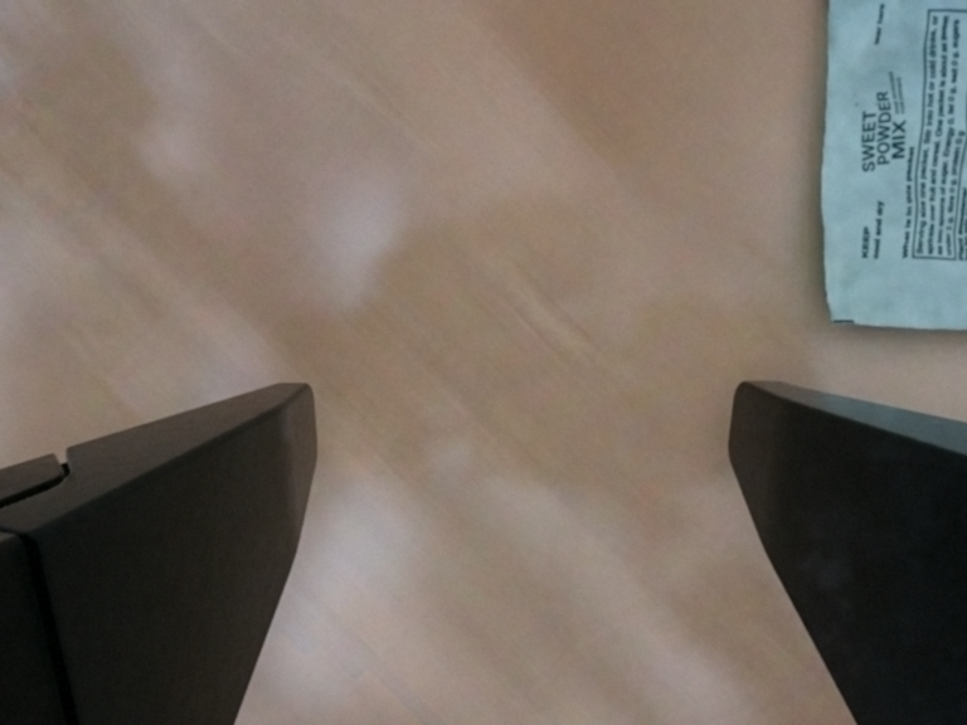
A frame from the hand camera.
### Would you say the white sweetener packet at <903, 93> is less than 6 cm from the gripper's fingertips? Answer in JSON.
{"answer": false}

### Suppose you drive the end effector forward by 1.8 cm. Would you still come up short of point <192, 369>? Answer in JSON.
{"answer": true}

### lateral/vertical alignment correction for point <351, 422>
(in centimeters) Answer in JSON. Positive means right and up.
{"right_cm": -2.9, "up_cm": -1.5}

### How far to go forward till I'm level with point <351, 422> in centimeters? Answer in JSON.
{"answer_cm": 3.5}

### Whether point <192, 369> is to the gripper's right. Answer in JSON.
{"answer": false}

